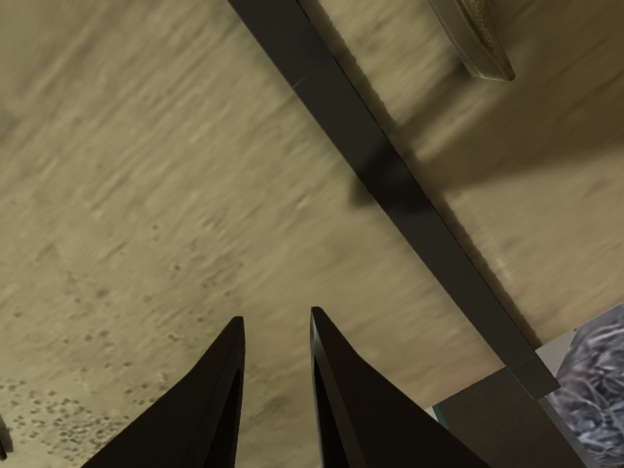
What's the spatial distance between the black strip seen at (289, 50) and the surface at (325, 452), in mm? approx 116 millimeters
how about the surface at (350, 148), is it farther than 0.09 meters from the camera Yep.
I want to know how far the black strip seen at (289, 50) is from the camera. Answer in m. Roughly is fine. Roughly 0.11 meters from the viewpoint.
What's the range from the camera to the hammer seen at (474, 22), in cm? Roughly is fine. Looks like 9 centimeters.
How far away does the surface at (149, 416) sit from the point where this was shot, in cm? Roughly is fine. 6 centimeters from the camera.
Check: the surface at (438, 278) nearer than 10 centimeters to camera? Nope.
